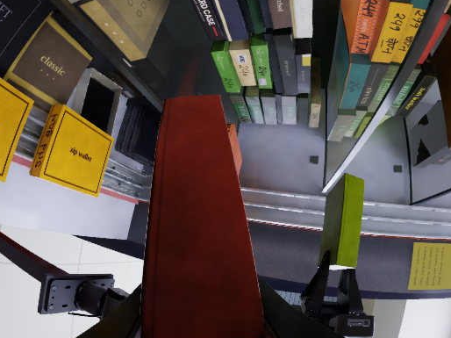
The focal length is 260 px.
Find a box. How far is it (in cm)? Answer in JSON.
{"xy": [203, 302], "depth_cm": 5.5}
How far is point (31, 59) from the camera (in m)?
0.27
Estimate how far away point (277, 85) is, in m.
0.41
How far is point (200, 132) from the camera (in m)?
0.11
